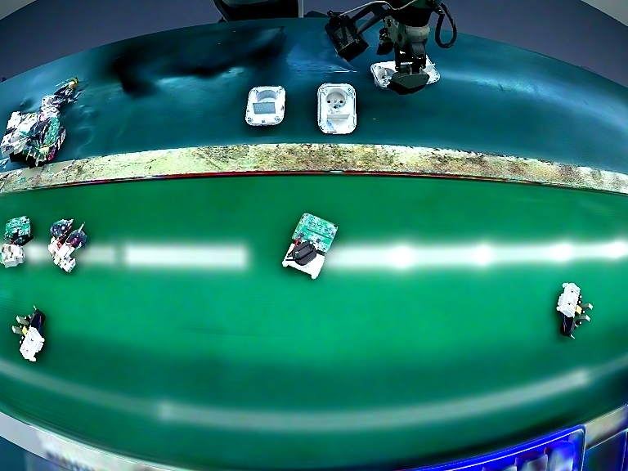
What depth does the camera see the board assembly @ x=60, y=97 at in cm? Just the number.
48.7
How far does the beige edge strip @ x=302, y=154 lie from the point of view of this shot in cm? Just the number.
45.0
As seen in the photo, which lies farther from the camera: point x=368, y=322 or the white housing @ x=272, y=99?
white housing @ x=272, y=99
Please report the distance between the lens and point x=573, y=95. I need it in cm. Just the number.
53.6
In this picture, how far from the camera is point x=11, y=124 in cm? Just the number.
46.1
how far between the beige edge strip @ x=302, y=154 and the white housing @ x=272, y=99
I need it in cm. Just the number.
12.0
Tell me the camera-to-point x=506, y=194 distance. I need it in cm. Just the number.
44.3
